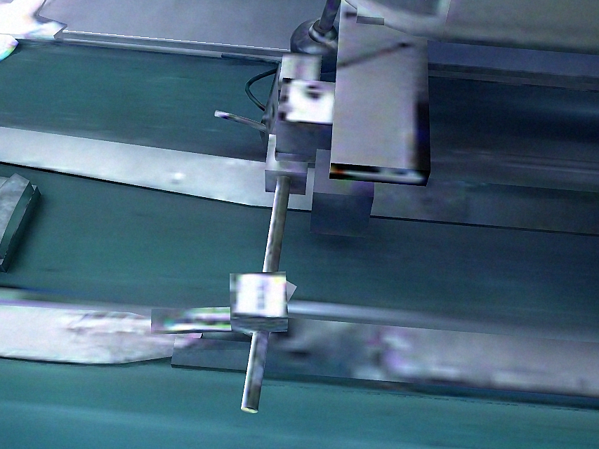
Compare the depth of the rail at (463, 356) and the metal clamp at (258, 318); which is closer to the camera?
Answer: The metal clamp.
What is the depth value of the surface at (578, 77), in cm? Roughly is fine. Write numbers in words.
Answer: Thirty-five centimetres.
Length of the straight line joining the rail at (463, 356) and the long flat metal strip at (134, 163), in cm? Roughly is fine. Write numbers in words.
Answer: Sixteen centimetres.
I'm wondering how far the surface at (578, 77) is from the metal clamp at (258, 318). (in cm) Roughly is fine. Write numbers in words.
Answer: Twenty-two centimetres.
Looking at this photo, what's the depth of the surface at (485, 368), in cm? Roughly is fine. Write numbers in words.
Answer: Twenty-six centimetres.
